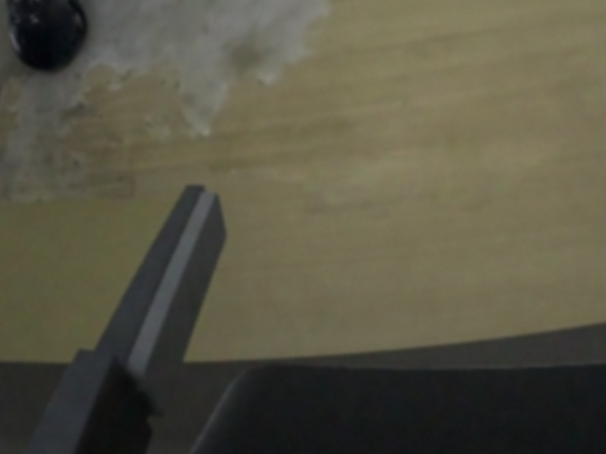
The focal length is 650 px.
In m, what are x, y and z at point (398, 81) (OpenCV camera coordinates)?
(0.064, -0.098, 0.423)

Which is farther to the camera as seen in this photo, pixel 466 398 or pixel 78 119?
pixel 78 119

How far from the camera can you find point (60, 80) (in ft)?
1.527

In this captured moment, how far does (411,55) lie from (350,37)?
45 millimetres

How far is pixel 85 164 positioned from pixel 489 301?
29.5 centimetres

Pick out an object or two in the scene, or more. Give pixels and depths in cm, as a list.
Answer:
- black mouse [35, 33]: 44.5 cm

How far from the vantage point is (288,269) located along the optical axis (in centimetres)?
41.7

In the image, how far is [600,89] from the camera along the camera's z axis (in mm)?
399

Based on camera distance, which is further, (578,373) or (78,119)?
(78,119)

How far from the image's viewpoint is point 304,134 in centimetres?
42.9

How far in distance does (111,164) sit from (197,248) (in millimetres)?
362

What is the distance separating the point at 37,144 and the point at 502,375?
1.588 feet

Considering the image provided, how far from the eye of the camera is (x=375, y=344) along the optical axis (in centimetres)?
40.0

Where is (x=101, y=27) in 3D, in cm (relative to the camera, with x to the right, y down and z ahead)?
(-16.0, -14.8, 46.7)

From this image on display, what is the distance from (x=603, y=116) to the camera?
0.396 metres

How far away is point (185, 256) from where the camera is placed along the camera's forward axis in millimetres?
106

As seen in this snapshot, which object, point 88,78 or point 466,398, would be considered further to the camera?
point 88,78

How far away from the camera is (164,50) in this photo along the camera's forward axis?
455mm
